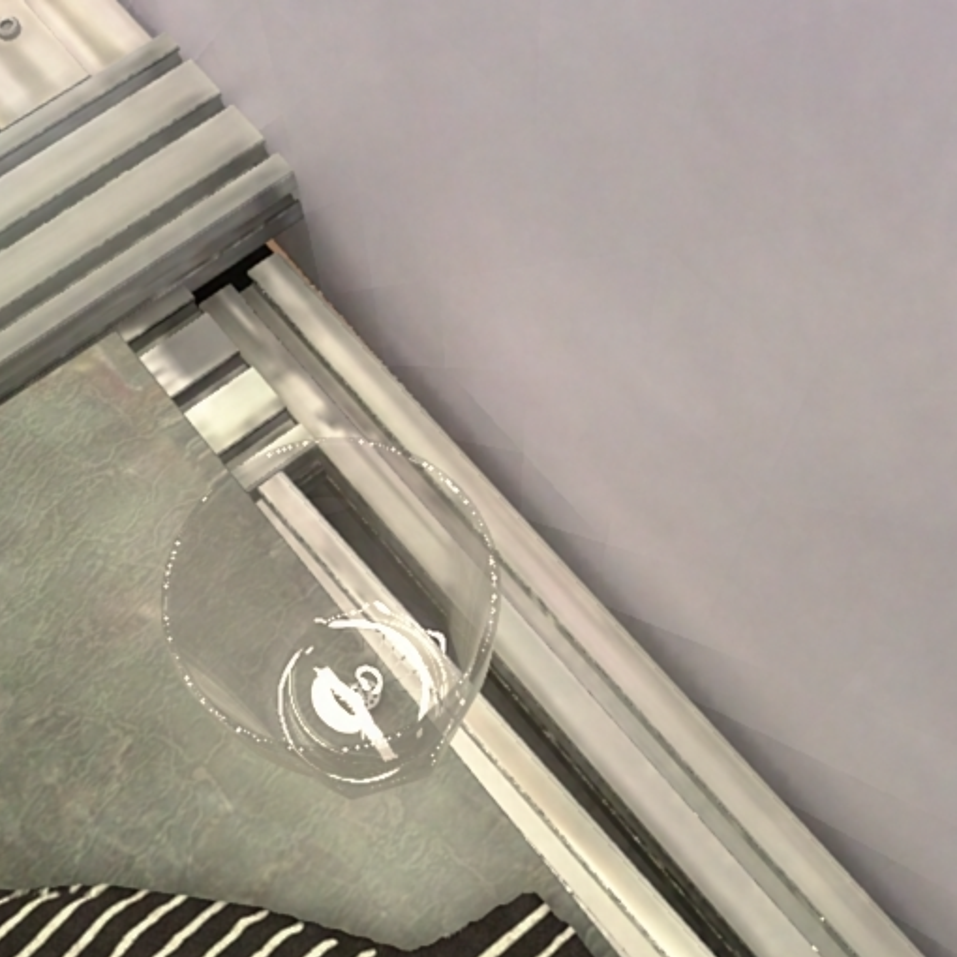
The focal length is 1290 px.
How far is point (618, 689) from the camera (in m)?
0.43
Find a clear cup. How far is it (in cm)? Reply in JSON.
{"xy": [310, 612], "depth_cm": 39.8}
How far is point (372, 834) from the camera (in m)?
0.39
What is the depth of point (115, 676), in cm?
41.2
